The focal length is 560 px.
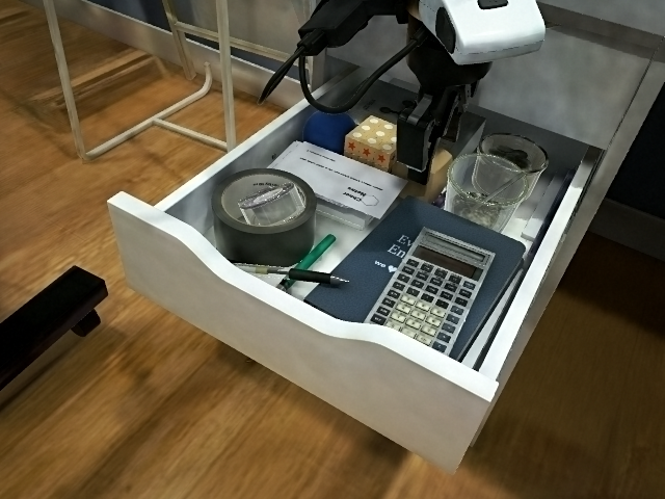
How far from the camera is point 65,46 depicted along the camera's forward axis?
75.17 inches

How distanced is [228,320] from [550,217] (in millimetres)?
360

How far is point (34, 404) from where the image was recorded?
945 mm

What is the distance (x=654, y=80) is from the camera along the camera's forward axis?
49.1cm

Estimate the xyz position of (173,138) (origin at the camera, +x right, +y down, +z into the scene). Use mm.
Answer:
(-445, -309, 1556)

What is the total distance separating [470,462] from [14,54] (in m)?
1.857

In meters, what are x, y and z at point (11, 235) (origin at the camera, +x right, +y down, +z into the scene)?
(-0.708, -0.031, 1.232)

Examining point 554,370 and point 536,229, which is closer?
point 536,229

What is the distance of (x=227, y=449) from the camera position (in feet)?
3.004

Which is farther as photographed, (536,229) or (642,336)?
(642,336)

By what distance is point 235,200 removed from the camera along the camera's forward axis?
1.830 feet

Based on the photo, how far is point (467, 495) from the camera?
2.929ft

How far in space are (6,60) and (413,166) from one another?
179.2 cm

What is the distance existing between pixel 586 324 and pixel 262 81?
114.6 cm

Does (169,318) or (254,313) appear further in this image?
(169,318)

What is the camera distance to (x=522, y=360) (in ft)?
3.599

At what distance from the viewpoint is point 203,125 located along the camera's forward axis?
1.619 meters
